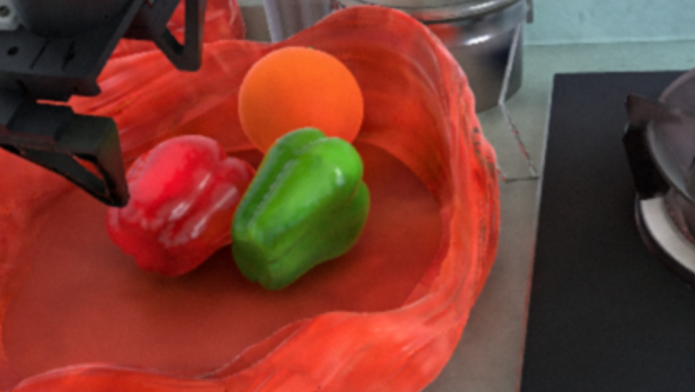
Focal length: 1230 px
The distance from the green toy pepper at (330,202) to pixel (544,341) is 0.14m.
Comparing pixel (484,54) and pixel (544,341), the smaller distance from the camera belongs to pixel (544,341).
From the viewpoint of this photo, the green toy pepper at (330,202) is 0.65m away.
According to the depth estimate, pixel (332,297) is 0.66m from the camera.
